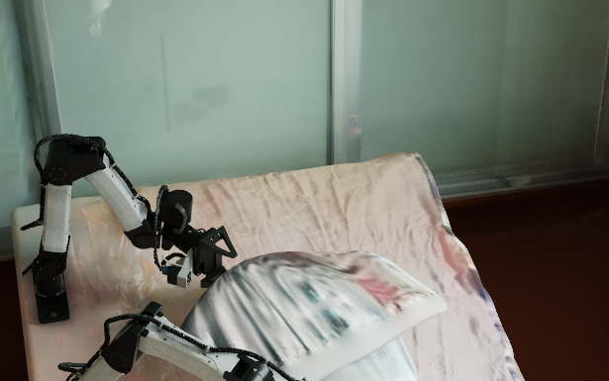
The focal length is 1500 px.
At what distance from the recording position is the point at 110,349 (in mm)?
2765

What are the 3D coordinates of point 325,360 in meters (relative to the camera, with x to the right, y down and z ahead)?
(0.042, 0.345, 3.034)

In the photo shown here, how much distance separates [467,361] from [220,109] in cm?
113.0

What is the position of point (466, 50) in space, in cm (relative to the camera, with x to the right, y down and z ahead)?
(44.6, -38.4, 412.0)

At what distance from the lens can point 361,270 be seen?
328.0cm

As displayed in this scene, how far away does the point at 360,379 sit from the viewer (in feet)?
9.939

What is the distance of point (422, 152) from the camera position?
4300 millimetres

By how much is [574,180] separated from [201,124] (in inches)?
45.26

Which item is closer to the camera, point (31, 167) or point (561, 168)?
point (31, 167)

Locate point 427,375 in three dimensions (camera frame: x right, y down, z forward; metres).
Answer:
(0.264, 0.398, 3.220)

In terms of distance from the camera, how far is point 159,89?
3.944 m

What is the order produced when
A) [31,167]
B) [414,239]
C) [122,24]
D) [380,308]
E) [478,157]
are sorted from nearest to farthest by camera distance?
1. [380,308]
2. [414,239]
3. [122,24]
4. [31,167]
5. [478,157]

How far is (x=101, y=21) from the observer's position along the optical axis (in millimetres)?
3789

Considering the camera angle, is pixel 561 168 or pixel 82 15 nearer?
pixel 82 15

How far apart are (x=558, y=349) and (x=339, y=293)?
0.913 metres

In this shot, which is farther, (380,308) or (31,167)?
(31,167)

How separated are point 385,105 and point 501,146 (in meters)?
0.400

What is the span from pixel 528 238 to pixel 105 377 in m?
1.714

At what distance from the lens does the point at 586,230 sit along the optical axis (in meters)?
4.251

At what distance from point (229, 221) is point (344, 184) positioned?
30.8 cm

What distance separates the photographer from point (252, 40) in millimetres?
3910

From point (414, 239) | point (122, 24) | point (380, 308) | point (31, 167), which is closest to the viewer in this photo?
point (380, 308)

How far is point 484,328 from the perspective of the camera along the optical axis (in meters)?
3.333
